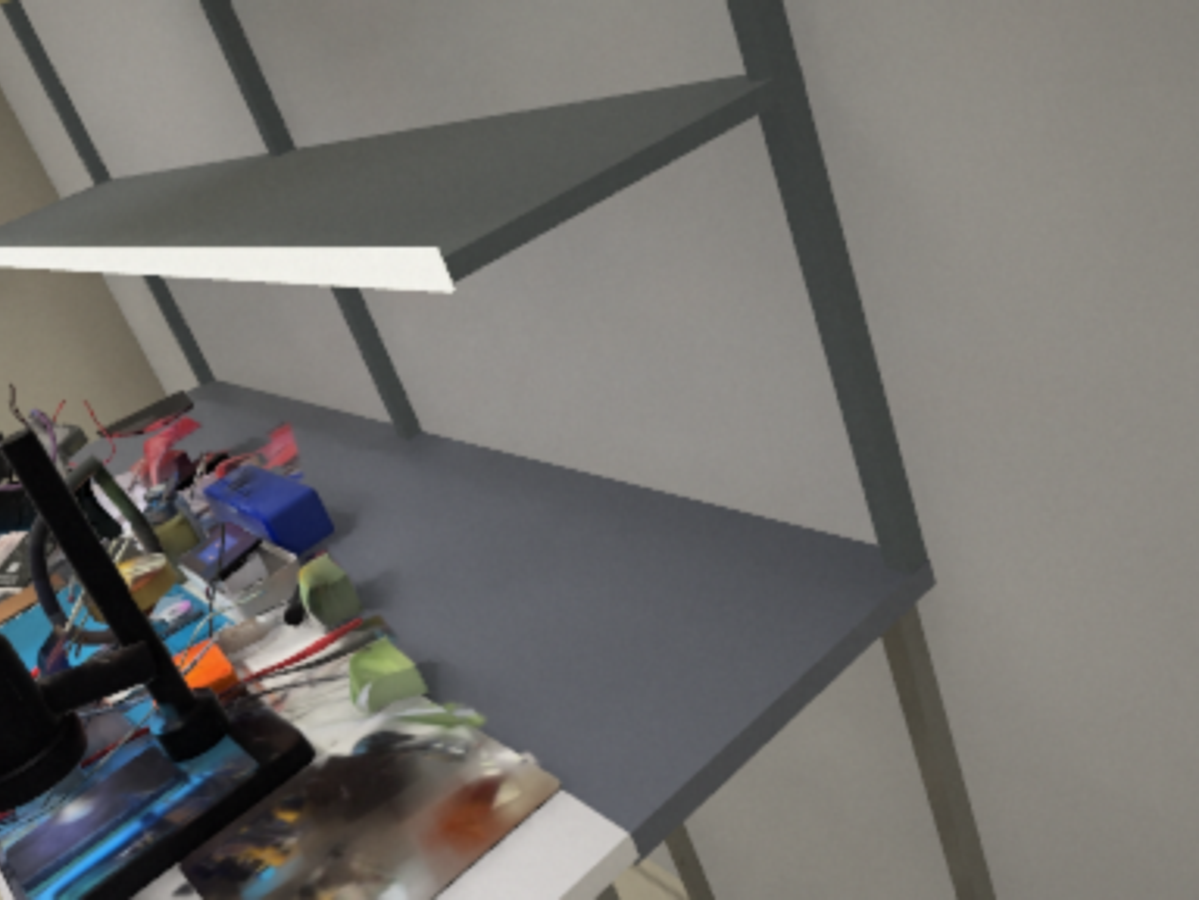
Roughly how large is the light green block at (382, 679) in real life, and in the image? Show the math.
Actual size ≈ 6.6 cm
Opposite edges: (368, 644), (391, 702)
Size in the image = √((391 − 368)² + (702 − 644)²) = 62 px
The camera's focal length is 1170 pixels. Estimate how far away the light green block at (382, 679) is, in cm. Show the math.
Distance = focal length × actual size ÷ size in the image = 1170 × 6.6 ÷ 62 = 124.5 cm
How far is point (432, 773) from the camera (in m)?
1.045
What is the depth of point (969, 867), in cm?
123.1
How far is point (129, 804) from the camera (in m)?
1.105
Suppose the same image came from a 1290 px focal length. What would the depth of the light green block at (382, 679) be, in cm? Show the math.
Distance = focal length × actual size ÷ size in the image = 1290 × 6.6 ÷ 62 = 137.3 cm
